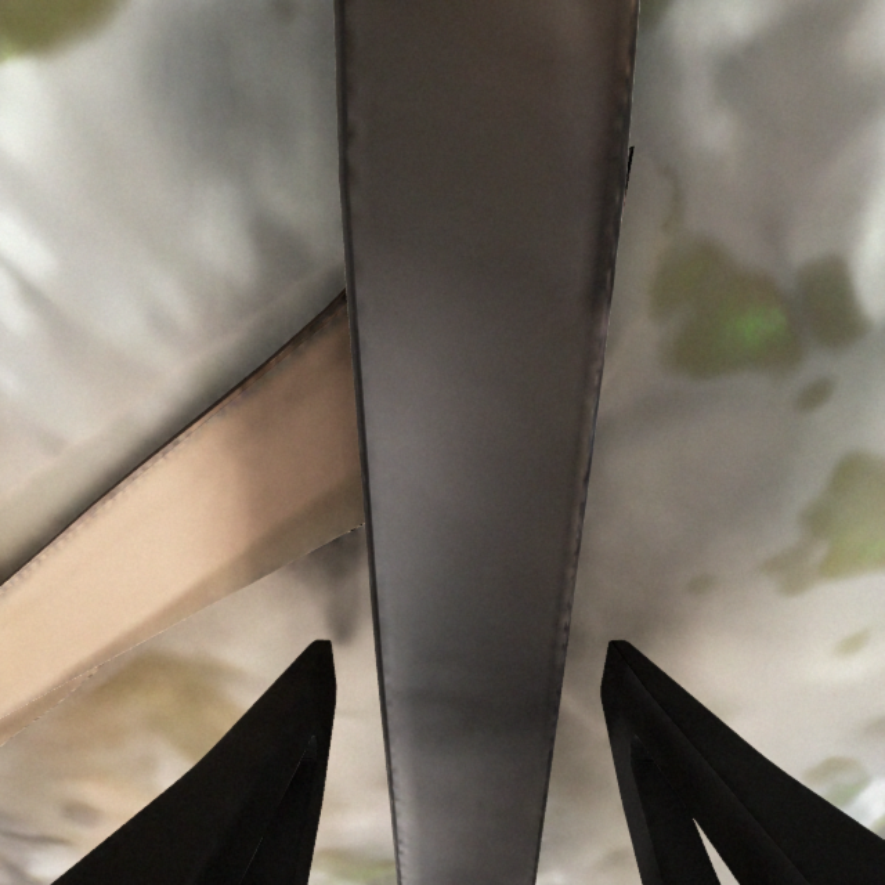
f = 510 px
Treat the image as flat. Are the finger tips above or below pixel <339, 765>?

Above.

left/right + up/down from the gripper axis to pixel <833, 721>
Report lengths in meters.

0.080 meters to the right, then 0.025 meters down.

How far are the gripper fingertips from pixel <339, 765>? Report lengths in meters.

Approximately 0.048 meters.

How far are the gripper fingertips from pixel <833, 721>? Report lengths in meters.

Approximately 0.084 meters.

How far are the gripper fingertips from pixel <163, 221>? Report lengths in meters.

Approximately 0.086 meters.

